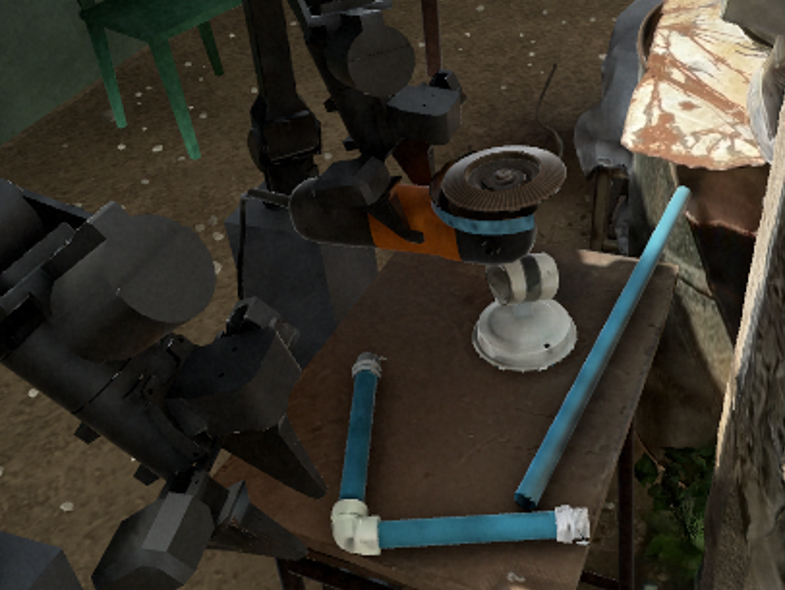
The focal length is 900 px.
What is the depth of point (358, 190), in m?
0.76
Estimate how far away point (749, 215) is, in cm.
127.0
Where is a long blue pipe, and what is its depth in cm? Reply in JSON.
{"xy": [604, 351], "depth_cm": 91.5}
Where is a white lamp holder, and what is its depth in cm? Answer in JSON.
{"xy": [515, 335], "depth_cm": 93.0}
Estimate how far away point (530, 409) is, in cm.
88.0
